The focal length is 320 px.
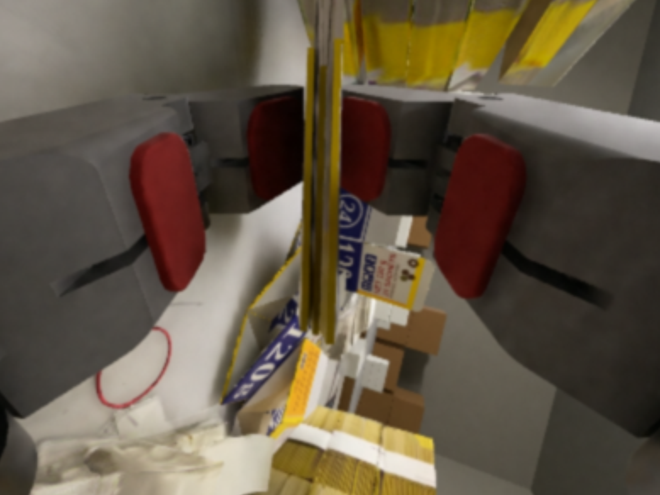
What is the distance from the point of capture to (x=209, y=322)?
0.235 m

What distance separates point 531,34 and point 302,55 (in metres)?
0.186

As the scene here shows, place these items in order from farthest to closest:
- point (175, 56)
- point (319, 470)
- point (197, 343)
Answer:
point (319, 470) > point (197, 343) > point (175, 56)

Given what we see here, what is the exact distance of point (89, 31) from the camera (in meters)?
0.115

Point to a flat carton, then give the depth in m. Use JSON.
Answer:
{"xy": [309, 146], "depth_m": 0.076}

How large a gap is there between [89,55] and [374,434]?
59.3 cm

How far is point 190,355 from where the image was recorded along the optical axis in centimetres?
21.9

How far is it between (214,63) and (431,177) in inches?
6.20

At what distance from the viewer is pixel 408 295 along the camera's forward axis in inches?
18.15

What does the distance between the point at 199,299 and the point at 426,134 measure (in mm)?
184

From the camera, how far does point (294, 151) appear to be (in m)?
0.115

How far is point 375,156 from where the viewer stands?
0.100 meters

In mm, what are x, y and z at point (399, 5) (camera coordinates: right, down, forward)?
(50, -182, 253)

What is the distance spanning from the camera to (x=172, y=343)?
197 mm

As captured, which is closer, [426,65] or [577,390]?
[577,390]

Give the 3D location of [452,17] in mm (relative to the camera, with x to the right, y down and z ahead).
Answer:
(89, -172, 255)

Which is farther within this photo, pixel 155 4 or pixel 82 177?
pixel 155 4

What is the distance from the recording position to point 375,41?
0.967ft
